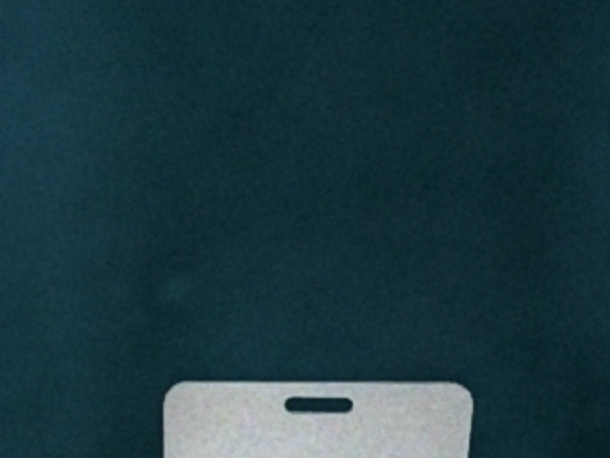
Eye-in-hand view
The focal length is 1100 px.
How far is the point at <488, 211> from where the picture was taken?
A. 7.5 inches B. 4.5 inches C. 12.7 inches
A
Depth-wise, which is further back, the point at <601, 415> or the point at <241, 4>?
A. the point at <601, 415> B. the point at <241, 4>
A
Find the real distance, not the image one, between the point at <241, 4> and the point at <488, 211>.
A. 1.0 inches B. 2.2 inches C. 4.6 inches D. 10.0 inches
B
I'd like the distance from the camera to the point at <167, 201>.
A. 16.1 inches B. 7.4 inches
B
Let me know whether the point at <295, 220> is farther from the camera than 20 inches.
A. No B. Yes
A
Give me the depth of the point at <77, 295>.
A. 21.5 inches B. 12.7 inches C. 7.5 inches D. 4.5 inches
C
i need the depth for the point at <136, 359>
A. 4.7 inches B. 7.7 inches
B
